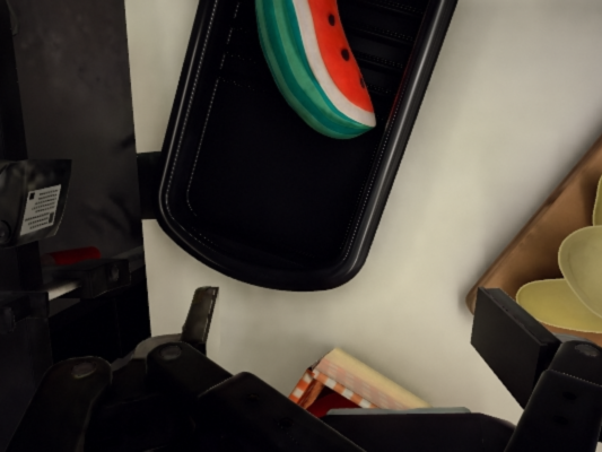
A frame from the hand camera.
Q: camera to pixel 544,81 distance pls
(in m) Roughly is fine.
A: 0.31 meters
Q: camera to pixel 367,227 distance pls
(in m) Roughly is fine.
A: 0.31 meters
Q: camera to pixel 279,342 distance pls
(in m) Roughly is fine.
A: 0.36 meters
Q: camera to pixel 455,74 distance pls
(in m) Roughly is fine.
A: 0.32 meters
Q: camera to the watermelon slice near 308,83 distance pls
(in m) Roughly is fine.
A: 0.28 meters
